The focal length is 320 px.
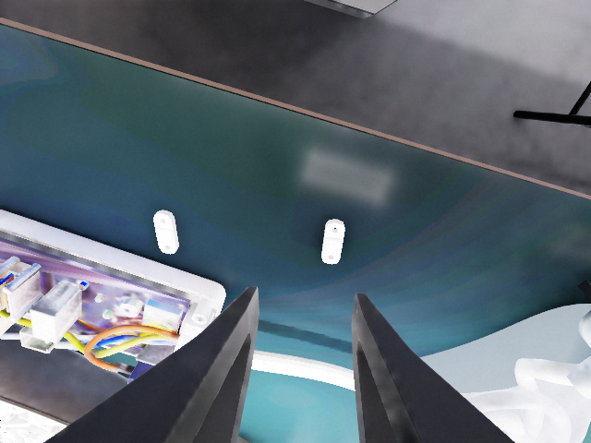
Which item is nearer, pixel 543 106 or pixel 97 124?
pixel 97 124

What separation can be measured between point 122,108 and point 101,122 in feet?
0.04

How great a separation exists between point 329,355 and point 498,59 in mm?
835

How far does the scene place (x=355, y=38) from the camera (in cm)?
72.5

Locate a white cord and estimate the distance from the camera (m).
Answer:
(314, 371), 0.149 m

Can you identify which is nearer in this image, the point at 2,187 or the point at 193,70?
the point at 2,187

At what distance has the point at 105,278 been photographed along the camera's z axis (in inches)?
5.37

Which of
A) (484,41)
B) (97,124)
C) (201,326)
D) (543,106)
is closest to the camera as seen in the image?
(97,124)

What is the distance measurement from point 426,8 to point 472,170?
757mm

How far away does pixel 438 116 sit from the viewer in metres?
0.80

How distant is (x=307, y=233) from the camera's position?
13.4 centimetres

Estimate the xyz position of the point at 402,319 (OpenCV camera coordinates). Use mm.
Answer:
(53, 48, 155)

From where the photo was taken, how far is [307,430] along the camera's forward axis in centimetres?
21.9

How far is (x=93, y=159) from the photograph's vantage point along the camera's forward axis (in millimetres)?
125

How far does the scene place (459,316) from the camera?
151 millimetres

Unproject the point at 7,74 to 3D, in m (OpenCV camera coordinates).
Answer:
(-0.101, -0.052, 0.110)

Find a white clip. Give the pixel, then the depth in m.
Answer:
(331, 247), 0.131 m

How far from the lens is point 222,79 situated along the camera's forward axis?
2.616 feet

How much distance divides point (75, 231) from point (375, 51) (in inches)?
30.31
